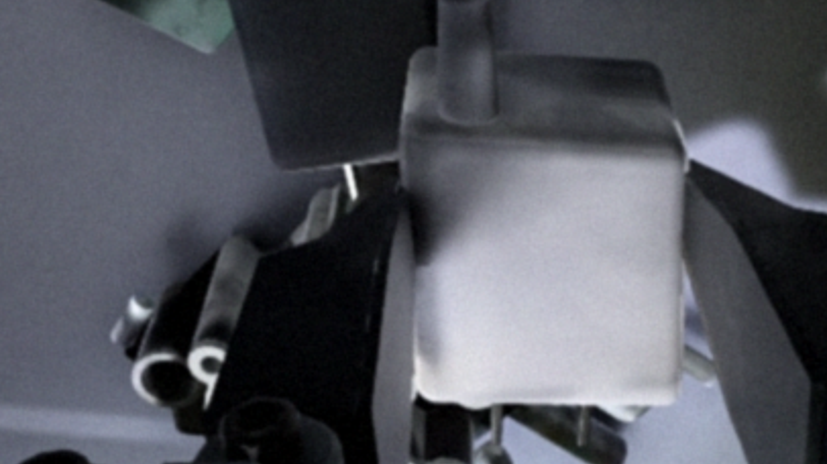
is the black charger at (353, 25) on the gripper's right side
No
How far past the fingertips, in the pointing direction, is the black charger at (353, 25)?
54 millimeters
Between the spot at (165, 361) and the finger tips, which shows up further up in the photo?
The finger tips
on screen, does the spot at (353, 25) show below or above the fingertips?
Above
